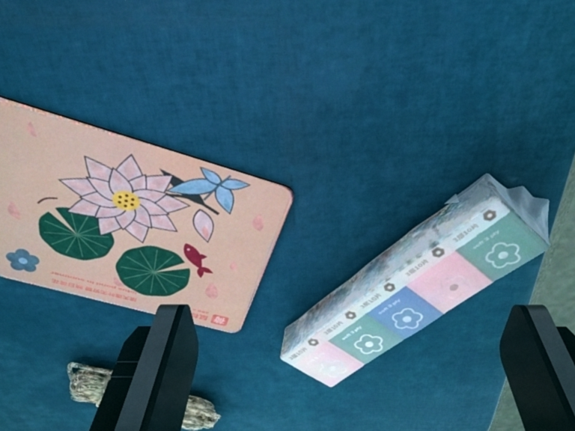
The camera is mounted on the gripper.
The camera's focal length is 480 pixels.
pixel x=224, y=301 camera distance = 50.8 cm.
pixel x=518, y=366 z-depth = 11.9 cm.
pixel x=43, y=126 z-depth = 40.0 cm.
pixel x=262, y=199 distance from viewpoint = 42.7 cm.
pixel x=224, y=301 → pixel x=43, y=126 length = 23.3 cm.
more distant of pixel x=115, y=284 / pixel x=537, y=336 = Pixel x=115, y=284.
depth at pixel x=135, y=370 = 11.0 cm.
